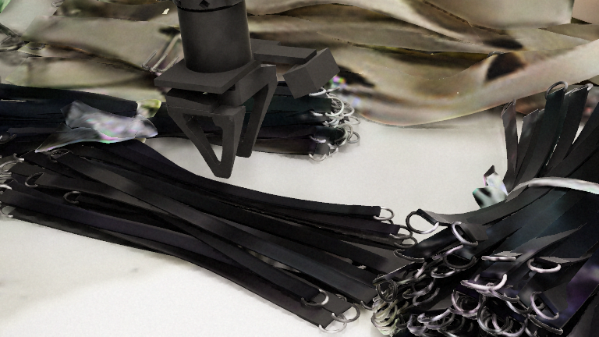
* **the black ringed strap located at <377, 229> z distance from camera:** 106.8 cm
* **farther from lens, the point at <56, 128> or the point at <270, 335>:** the point at <56, 128>
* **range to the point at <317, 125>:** 122.7 cm
